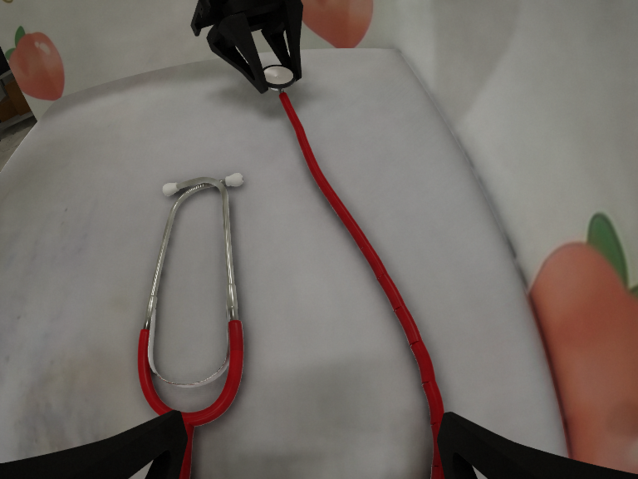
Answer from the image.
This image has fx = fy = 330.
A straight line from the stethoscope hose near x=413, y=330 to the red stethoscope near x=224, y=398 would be 11.4 centimeters long.
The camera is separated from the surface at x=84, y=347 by 18.3 centimeters.
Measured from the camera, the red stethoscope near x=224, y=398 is 16.2 centimeters away.
